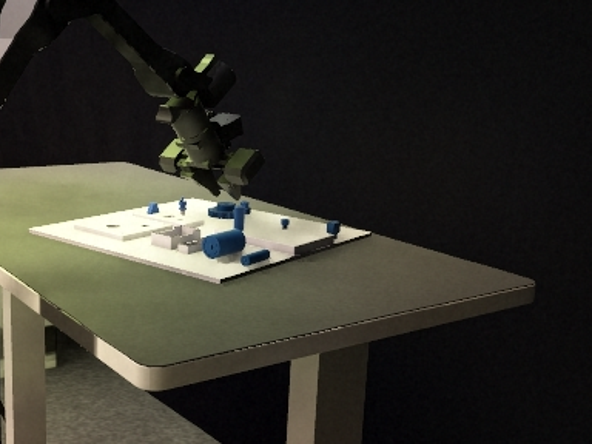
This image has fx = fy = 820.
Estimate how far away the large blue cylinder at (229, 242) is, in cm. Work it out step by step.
Real span: about 6.4 cm
Edge pixels: (202, 249), (245, 239)
Span in pixels = sqrt((245 - 202)^2 + (249 - 239)^2) = 44 px
Distance = focal length * real span / span in pixels = 820 * 6.4 / 44 = 119.3 cm
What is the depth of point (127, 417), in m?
2.580
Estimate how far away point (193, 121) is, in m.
1.262
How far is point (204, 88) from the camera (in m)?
1.249
